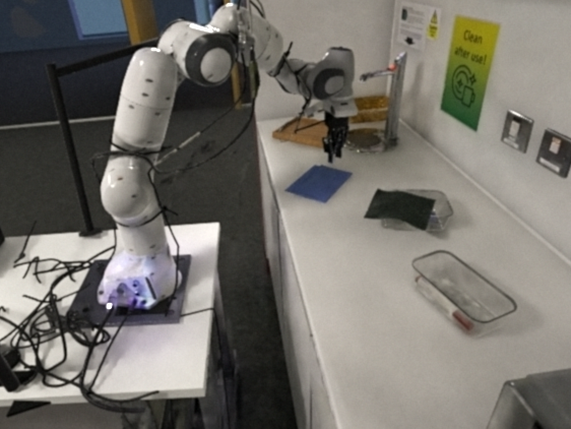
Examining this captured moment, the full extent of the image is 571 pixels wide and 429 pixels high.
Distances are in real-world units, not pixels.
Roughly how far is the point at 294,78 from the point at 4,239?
111.7 cm

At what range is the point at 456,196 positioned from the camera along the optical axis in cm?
113.6

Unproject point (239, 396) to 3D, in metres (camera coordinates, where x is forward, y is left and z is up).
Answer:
(1.623, 0.214, -0.704)

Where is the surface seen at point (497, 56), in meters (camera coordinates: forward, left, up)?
(1.005, -0.522, 0.419)

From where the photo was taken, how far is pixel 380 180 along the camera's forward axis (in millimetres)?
1219

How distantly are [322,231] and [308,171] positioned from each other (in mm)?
320

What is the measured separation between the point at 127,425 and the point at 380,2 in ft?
5.265

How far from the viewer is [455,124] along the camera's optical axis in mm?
1234

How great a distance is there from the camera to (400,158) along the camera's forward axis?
52.57 inches

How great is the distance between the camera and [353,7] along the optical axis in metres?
1.455

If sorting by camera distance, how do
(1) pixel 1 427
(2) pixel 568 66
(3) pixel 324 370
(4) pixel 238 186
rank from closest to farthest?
(3) pixel 324 370 → (2) pixel 568 66 → (1) pixel 1 427 → (4) pixel 238 186

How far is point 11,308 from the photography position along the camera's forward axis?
99.6 centimetres

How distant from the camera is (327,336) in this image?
29.90 inches

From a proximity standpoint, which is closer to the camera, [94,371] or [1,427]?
[94,371]

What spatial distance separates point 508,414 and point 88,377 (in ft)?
2.591

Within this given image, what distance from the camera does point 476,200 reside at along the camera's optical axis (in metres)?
1.118

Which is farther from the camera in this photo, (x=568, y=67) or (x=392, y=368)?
(x=568, y=67)
